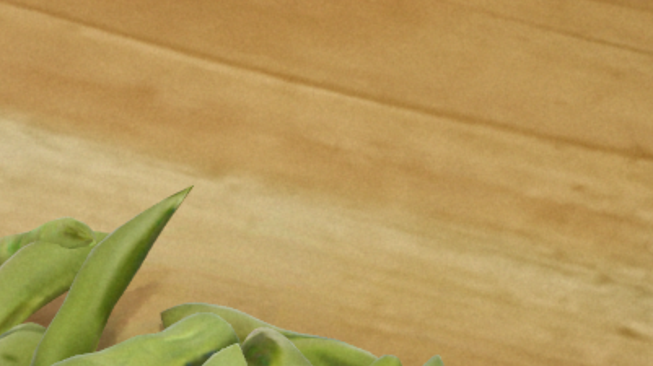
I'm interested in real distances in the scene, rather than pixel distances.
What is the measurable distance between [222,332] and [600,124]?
0.128 metres

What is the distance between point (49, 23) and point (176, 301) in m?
0.092

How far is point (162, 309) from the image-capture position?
916mm

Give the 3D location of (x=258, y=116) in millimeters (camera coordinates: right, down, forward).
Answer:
(-13, -13, 965)

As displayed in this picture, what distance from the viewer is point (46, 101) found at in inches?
38.05

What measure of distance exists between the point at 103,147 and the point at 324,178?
0.044m

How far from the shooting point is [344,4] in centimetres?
99.7

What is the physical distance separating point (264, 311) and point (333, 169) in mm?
46

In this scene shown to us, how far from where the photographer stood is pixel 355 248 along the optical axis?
93.3cm

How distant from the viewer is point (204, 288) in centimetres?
92.1

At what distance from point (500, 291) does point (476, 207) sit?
0.086 feet

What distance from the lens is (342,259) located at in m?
0.930

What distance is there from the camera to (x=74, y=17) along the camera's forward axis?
0.990 meters

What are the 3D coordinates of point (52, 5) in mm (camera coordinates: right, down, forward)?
(-55, -36, 992)

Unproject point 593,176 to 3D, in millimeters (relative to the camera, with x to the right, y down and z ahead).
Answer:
(51, -1, 954)

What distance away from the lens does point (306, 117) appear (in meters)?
0.965

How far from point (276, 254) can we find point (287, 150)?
3.3cm

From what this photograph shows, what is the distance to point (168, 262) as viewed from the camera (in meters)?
0.927
